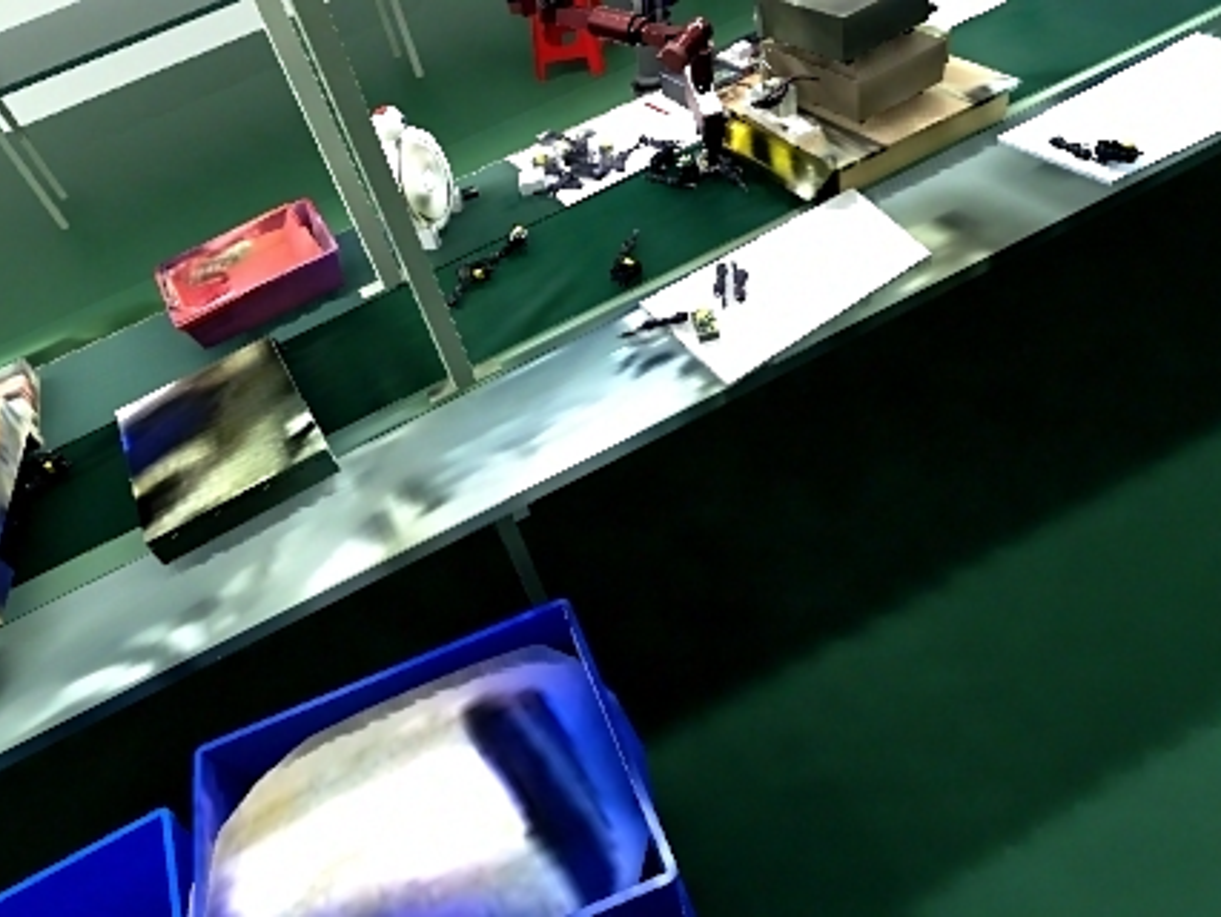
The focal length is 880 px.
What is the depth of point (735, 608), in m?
2.132
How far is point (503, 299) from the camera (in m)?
1.868
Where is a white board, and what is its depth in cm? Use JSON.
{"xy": [1179, 75], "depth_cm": 182.6}
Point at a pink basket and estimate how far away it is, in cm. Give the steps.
Pixel: (265, 262)
Opposite edges: (174, 300), (309, 232)
Span in pixels = √((309 - 174)² + (300 - 232)²) = 151 px
True span ≈ 35.0 cm
Depth = focal length · true span / span in pixels = 880 · 35.0 / 151 = 204.0 cm
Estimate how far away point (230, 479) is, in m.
1.558
